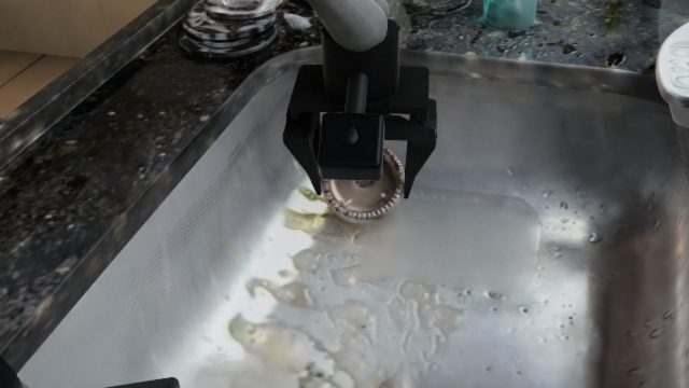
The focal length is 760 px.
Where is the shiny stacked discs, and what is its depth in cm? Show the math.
Location: (193, 22)
Edges: (182, 20), (267, 28)
Apparent span = sqrt((267 - 182)^2 + (28 - 20)^2) = 85 px
Actual span: about 7.7 cm
Distance = focal length * actual span / apparent span = 760 * 7.7 / 85 = 68.8 cm
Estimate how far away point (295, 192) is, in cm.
67.8
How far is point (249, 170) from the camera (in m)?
0.627
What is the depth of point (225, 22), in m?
0.668
